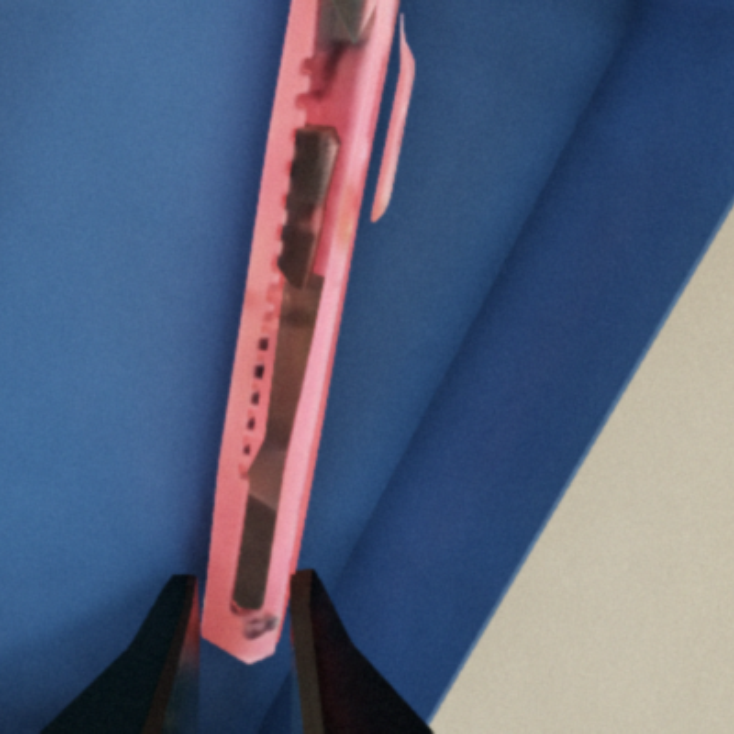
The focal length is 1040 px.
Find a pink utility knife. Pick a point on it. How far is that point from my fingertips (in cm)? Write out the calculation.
Where the fingertips would meet: pixel (248, 634), depth ≈ 19.5 cm
Pink utility knife: pixel (312, 122), depth ≈ 15.3 cm
Ahead = object depth − fingertip depth = 15.3 − 19.5 = -4.2 cm
Right of the fingertips ≈ 1.1 cm
Down from the fingertips ≈ -8.7 cm
Straight-line distance = √(ahead² + right² + down²) = √((-4.2)² + 1.1² + (-8.7)²) = 9.7 cm
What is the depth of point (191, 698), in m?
0.18
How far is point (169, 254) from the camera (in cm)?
16.0
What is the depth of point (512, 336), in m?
0.19
